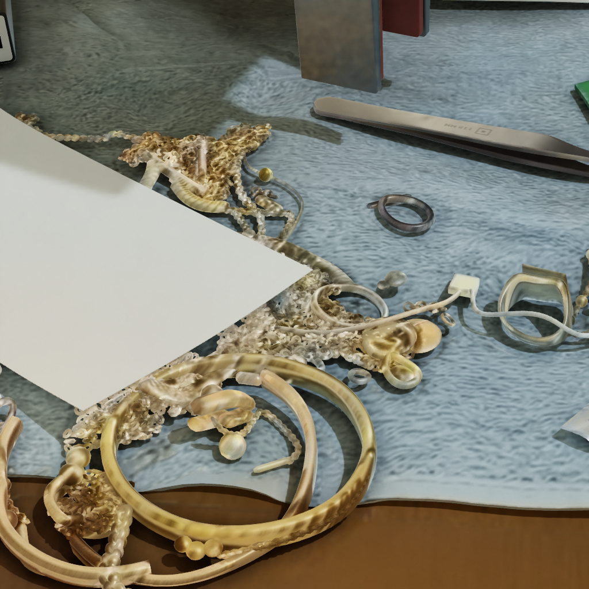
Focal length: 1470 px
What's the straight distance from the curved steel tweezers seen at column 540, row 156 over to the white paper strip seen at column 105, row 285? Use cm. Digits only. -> 13.6
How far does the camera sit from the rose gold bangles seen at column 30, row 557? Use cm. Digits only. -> 32.3
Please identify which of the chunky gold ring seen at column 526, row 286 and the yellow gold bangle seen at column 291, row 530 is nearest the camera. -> yellow gold bangle
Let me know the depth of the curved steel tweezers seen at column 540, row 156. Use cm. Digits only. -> 43.3
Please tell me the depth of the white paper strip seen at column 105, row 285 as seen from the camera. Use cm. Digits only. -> 38.8
